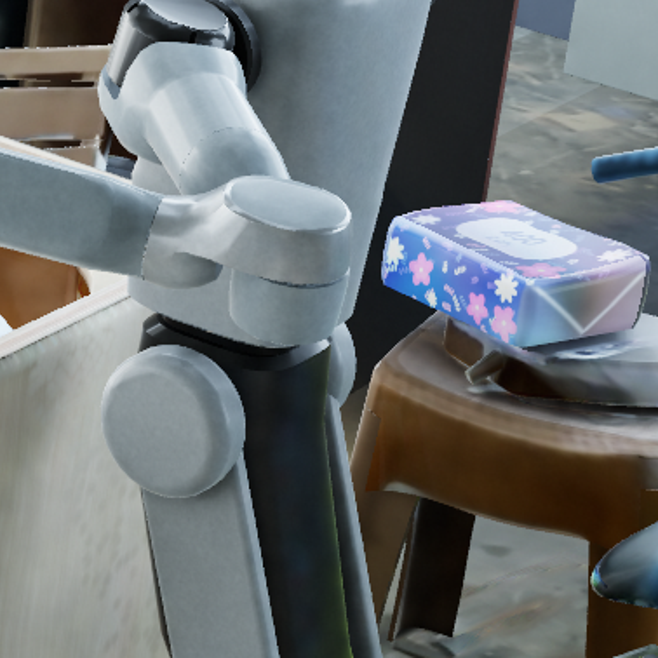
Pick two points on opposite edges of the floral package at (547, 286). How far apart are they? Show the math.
Physical size ≈ 32.1 cm
Endpoints: (389, 226), (638, 321)
Size in the image = √((638 - 389)² + (321 - 226)²) = 267 px
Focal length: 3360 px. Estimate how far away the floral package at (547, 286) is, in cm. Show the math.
Distance = focal length × physical size / size in the image = 3360 × 32.1 / 267 = 404.0 cm
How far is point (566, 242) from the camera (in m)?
4.037
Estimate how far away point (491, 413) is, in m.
3.939
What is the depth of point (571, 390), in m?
3.965
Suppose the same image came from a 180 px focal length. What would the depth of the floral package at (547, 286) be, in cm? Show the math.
Distance = focal length × physical size / size in the image = 180 × 32.1 / 267 = 21.6 cm
